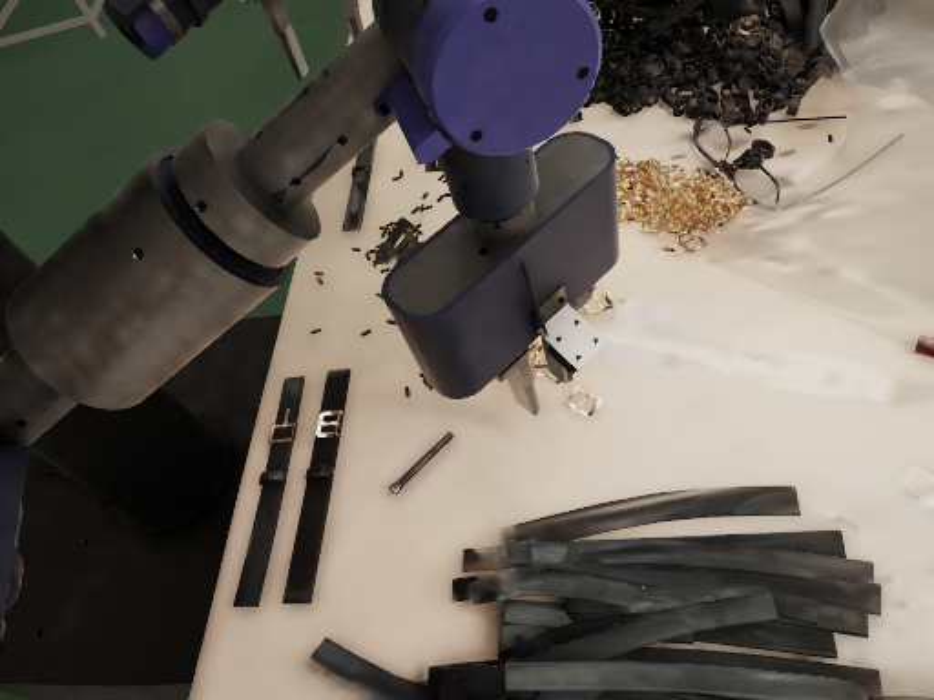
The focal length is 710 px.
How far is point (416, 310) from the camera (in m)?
0.37
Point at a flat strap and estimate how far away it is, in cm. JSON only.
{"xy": [360, 190], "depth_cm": 76.2}
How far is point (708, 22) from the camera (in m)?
0.77
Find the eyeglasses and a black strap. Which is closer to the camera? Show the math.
Eyeglasses: pixel (714, 137), depth ≈ 68.0 cm
Black strap: pixel (305, 575), depth ≈ 51.7 cm
Comparison: 51.7 < 68.0
Answer: black strap
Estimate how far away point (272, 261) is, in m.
0.29
